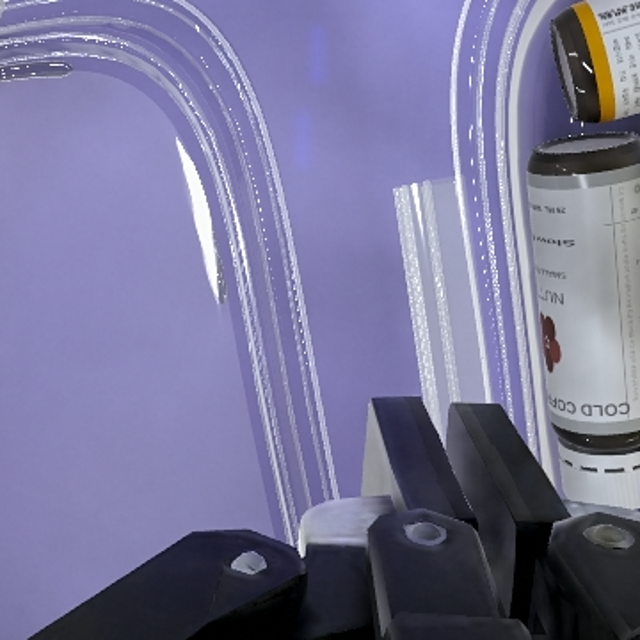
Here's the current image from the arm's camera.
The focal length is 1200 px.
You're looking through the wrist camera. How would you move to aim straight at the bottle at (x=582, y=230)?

4.4 cm right / 1.5 cm up.

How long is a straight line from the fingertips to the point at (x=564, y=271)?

9.0 cm.

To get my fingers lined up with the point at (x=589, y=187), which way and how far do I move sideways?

4.4 cm right.

